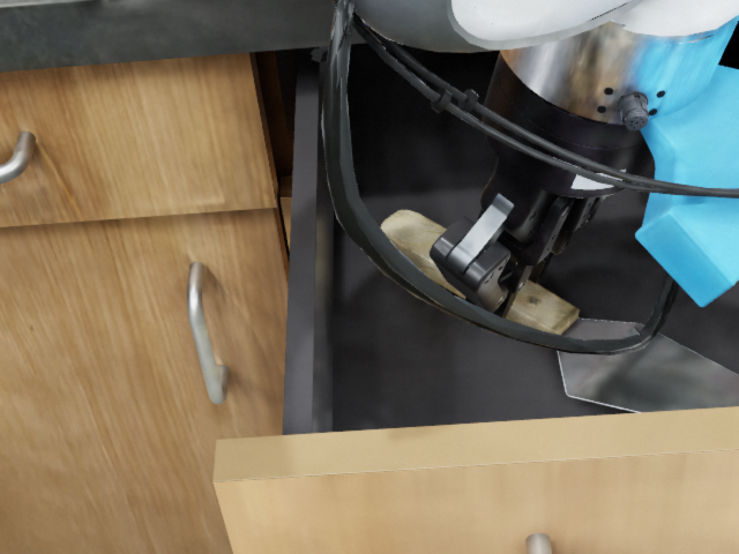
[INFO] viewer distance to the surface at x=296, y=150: 64 cm
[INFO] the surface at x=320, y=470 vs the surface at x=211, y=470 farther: the surface at x=211, y=470
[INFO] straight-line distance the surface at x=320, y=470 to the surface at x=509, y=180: 15 cm
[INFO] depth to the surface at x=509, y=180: 54 cm
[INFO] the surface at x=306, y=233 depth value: 59 cm
